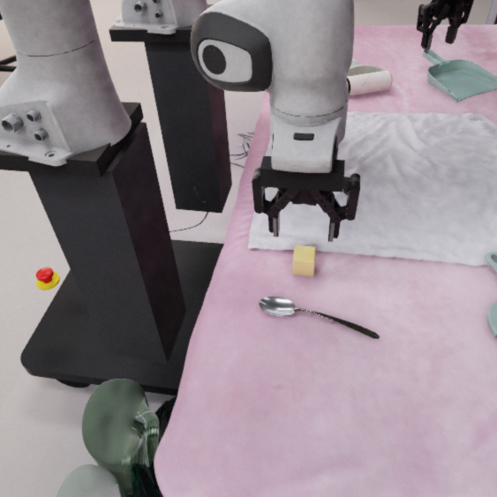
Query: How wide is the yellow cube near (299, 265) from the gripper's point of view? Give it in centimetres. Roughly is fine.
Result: 3 centimeters
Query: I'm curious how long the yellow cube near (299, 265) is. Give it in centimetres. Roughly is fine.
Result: 4 centimeters
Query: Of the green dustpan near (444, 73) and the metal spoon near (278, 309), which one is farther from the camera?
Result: the green dustpan
